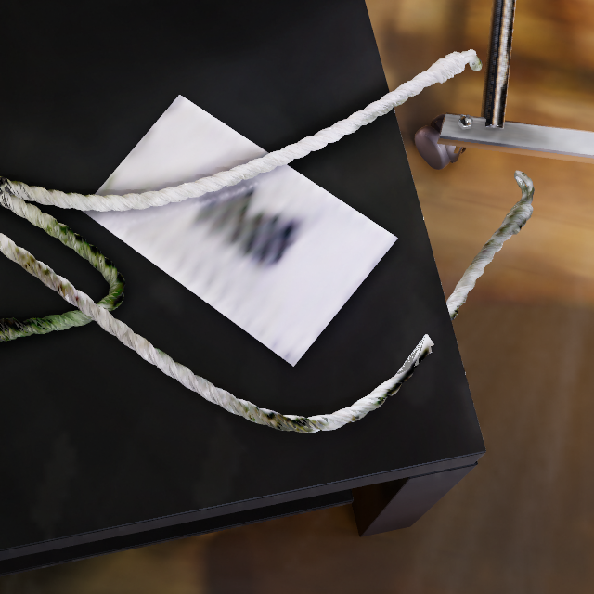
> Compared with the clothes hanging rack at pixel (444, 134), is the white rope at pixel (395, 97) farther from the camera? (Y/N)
N
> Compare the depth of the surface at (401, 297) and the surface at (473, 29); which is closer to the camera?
the surface at (401, 297)
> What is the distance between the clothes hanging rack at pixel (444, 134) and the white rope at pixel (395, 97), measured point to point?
0.385m
